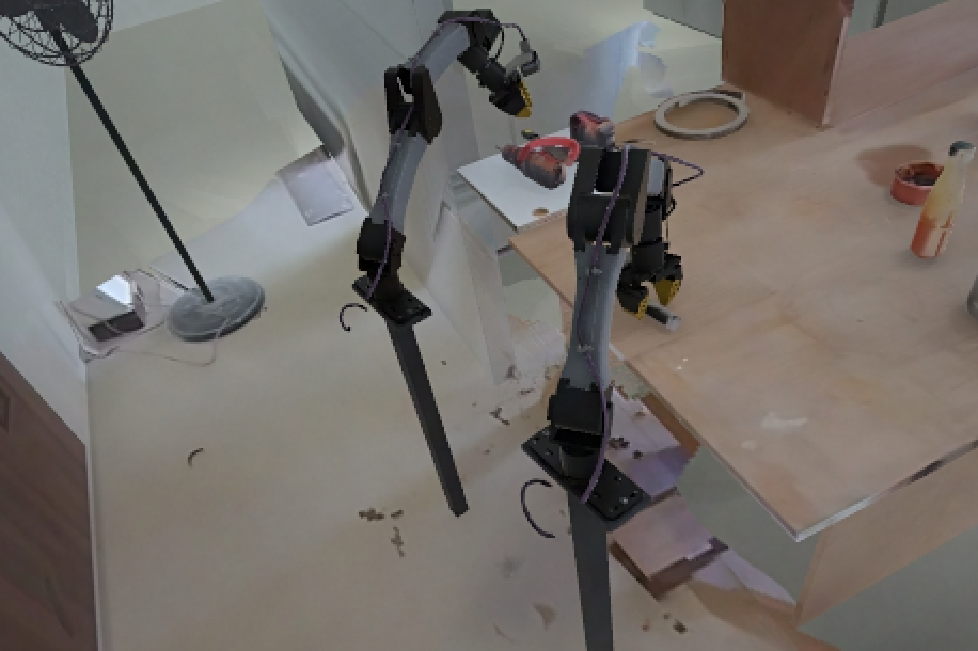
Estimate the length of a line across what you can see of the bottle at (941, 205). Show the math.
True size ≈ 17.2 cm
Opposite edges: (922, 257), (957, 164)
Size in pixels = √((957 − 922)² + (257 − 164)²) = 99 px
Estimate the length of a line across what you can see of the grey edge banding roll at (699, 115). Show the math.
True size ≈ 23.3 cm
Opposite edges: (656, 115), (749, 115)
Size in pixels = 749 − 656 = 93 px
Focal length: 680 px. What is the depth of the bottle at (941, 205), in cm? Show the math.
Depth = focal length × true size / size in pixels = 680 × 17.2 / 99 = 118.1 cm
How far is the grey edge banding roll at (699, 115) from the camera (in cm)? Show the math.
Depth = focal length × true size / size in pixels = 680 × 23.3 / 93 = 170.4 cm
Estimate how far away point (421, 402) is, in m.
1.618
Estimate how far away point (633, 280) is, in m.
1.183
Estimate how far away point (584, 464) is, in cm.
97.6
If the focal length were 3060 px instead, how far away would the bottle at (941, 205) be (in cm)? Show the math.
Depth = focal length × true size / size in pixels = 3060 × 17.2 / 99 = 531.6 cm
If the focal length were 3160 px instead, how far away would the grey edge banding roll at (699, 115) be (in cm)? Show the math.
Depth = focal length × true size / size in pixels = 3160 × 23.3 / 93 = 791.7 cm
